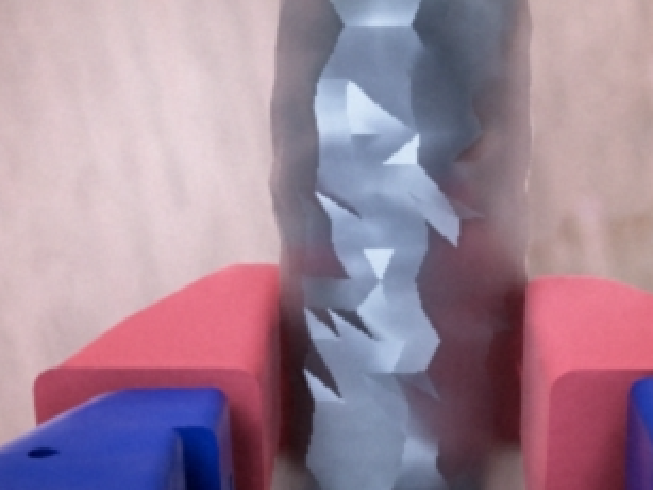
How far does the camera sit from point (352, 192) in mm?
98

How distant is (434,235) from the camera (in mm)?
99

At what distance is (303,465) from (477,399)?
12 mm

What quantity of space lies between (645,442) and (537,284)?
0.96 inches

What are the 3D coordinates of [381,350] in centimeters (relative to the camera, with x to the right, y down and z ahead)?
(0.4, 0.7, 9.9)

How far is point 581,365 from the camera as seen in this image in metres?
0.084

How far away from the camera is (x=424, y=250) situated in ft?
0.323

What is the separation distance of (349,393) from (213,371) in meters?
0.012

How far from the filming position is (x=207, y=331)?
0.098 metres

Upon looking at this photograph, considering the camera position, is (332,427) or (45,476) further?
(332,427)

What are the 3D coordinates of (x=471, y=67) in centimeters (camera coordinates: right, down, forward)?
(0.9, -1.1, 9.8)

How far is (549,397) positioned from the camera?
0.084 m

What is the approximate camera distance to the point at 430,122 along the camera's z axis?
0.097 m

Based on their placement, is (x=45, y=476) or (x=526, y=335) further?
(x=526, y=335)

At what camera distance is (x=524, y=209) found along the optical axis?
10.4 cm

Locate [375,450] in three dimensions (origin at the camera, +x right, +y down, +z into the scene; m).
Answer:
(0.003, 0.014, 0.100)

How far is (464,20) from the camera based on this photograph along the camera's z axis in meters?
0.098

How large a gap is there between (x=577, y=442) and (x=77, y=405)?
30 millimetres

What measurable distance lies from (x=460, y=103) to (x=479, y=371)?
0.059 feet
